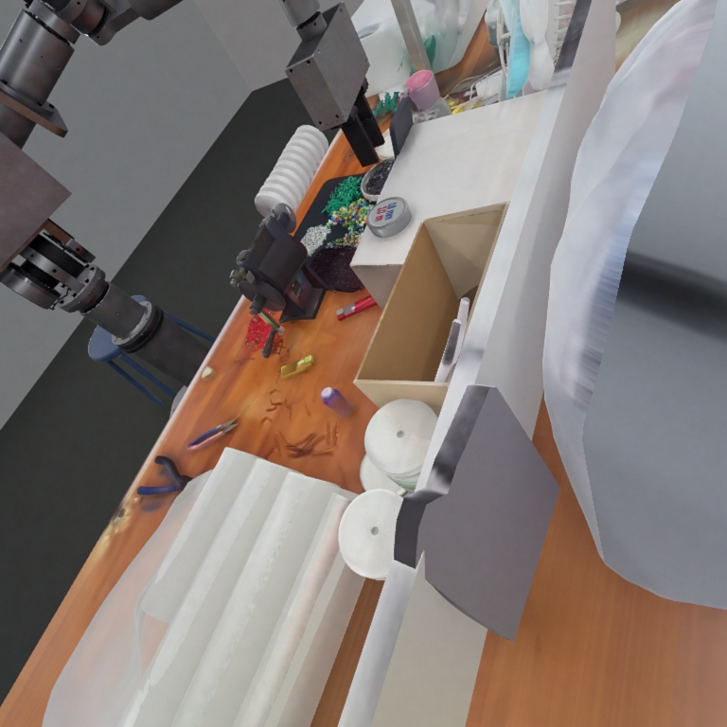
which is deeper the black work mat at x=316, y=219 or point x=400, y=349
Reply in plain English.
Seen from the camera, of the black work mat at x=316, y=219 and point x=400, y=349 the further one is the black work mat at x=316, y=219.
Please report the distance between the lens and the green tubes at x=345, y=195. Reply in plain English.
Measured from the camera, the green tubes at x=345, y=195 is 0.862 m away.
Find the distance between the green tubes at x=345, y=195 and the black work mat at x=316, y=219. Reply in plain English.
distance from the green tubes at x=345, y=195 to the black work mat at x=316, y=219 is roughly 0.077 m
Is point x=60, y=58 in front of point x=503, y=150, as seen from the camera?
No
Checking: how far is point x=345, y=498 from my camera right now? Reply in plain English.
In this image, the depth of point x=345, y=498 is roughly 0.435 m.
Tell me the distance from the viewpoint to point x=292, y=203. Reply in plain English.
The estimated depth of point x=292, y=203 from the camera is 0.644 m.
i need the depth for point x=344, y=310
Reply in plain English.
Point x=344, y=310 has a depth from the camera of 0.681 m.
